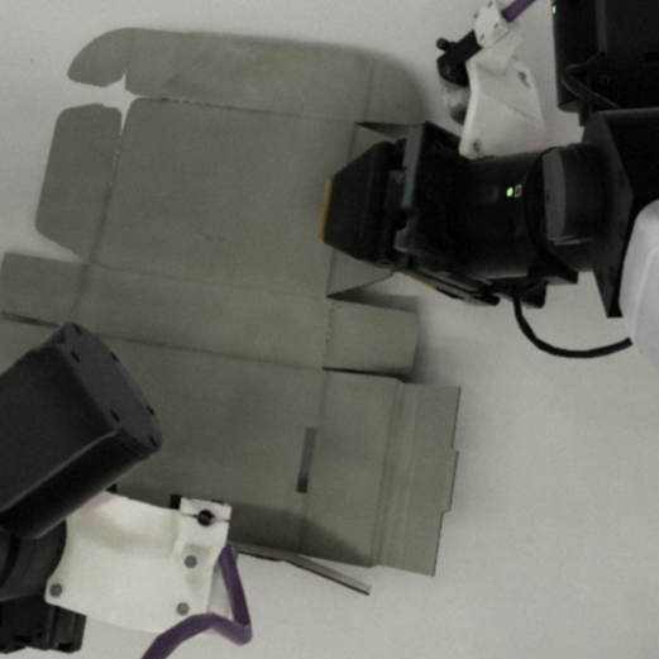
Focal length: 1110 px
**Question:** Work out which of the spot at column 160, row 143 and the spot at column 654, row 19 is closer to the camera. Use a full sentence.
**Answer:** Looking at the spot at column 160, row 143 and the spot at column 654, row 19, the camera sits closer to the spot at column 654, row 19.

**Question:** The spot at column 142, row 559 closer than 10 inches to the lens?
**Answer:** No

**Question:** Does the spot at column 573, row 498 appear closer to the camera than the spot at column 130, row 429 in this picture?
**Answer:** No

